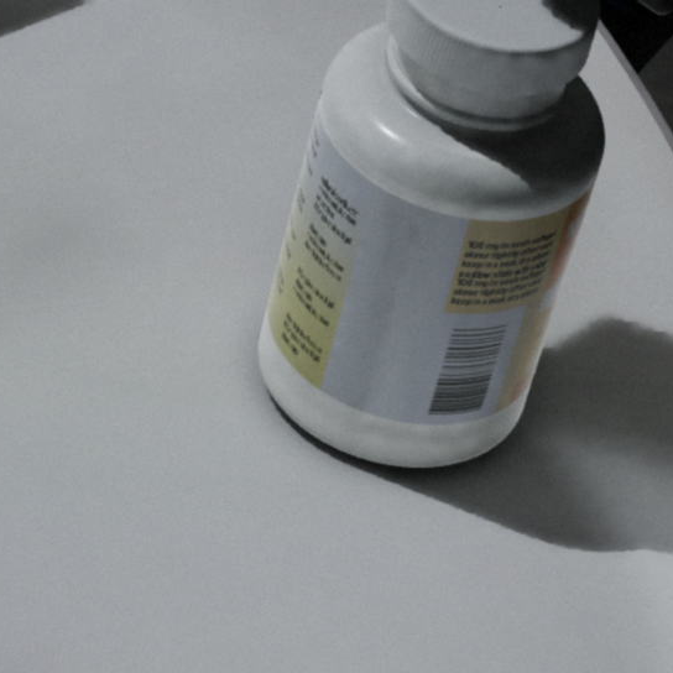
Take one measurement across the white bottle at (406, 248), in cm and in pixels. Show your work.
True size ≈ 5.6 cm
Endpoints: (289, 216), (560, 291)
Size in the image = √((560 − 289)² + (291 − 216)²) = 281 px
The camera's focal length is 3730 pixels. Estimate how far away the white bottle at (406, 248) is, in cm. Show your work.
Distance = focal length × true size ÷ size in the image = 3730 × 5.6 ÷ 281 = 74.3 cm
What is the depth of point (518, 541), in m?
0.757
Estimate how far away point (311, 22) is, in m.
0.877
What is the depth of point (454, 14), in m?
0.709
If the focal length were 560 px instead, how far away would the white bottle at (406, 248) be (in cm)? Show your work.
Distance = focal length × true size ÷ size in the image = 560 × 5.6 ÷ 281 = 11.2 cm
